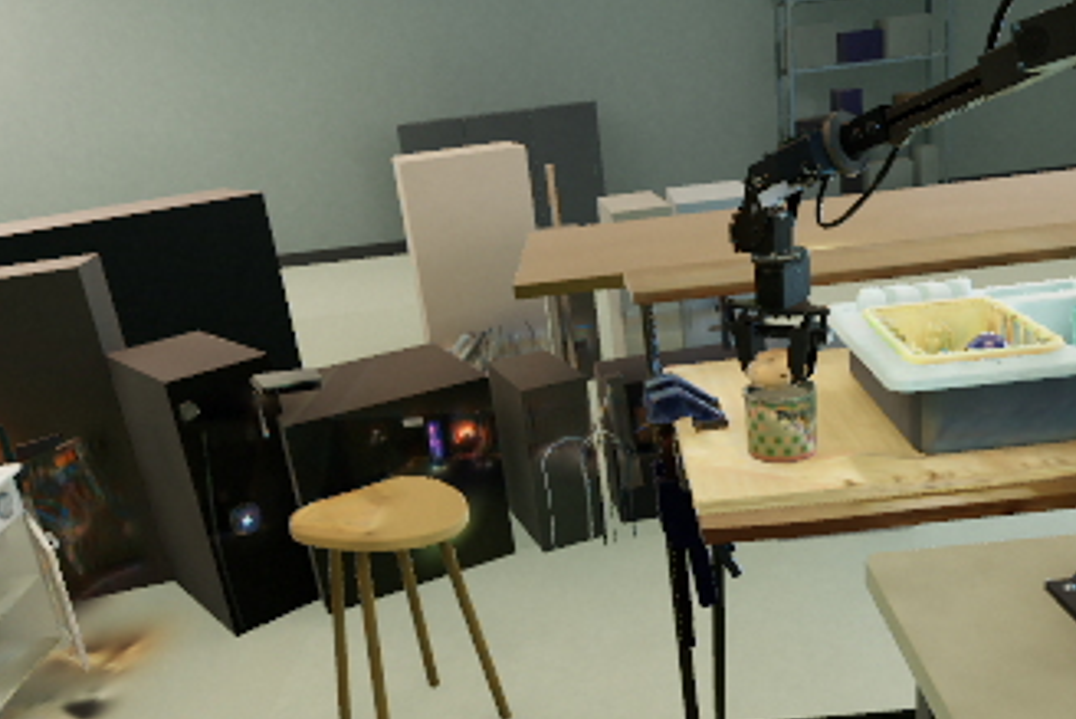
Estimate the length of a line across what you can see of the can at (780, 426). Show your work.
Physical size ≈ 6.2 cm
Edge pixels: (744, 426), (816, 426)
Size in the image = 816 − 744 = 72 px
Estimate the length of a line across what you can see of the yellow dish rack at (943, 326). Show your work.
Physical size ≈ 13.7 cm
Edge pixels: (879, 337), (1036, 322)
Size in the image = √((1036 − 879)² + (337 − 322)²) = 158 px
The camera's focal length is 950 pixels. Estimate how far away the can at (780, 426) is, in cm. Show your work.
Distance from the camera = focal length × physical size ÷ size in the image = 950 × 6.2 ÷ 72 = 81.8 cm
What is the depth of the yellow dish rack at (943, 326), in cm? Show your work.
Distance from the camera = focal length × physical size ÷ size in the image = 950 × 13.7 ÷ 158 = 82.4 cm
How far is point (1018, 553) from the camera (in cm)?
69.6
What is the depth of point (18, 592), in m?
2.06
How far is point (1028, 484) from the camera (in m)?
0.78
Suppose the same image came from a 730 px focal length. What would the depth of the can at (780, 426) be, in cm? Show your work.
Distance from the camera = focal length × physical size ÷ size in the image = 730 × 6.2 ÷ 72 = 62.9 cm
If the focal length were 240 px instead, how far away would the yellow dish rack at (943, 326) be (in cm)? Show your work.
Distance from the camera = focal length × physical size ÷ size in the image = 240 × 13.7 ÷ 158 = 20.8 cm
